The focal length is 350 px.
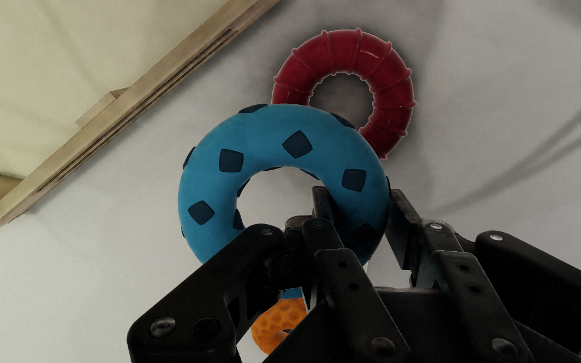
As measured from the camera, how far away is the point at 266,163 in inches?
5.56

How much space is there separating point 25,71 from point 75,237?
137 millimetres

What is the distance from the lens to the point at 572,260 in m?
0.287

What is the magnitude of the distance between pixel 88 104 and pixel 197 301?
221 mm

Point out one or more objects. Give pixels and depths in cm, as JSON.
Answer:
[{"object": "blue ring", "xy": [244, 134], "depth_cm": 13.6}, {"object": "red ring", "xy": [390, 93], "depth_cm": 21.6}]

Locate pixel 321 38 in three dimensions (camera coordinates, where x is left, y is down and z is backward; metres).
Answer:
(-0.019, -0.087, -0.210)

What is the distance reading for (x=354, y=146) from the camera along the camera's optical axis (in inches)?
5.50

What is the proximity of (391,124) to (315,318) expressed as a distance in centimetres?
16.4

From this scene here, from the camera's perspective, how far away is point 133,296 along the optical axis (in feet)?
1.050

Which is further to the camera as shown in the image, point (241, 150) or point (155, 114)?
point (155, 114)

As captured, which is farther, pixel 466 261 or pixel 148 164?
pixel 148 164

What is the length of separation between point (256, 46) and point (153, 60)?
0.071m

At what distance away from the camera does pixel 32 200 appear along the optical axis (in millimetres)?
257

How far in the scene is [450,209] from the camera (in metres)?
0.274

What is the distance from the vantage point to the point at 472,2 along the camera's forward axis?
219mm

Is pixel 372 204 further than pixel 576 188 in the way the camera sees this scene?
No

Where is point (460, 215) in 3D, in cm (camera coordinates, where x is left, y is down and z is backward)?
(-13.5, 2.7, -27.6)

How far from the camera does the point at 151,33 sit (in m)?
0.231
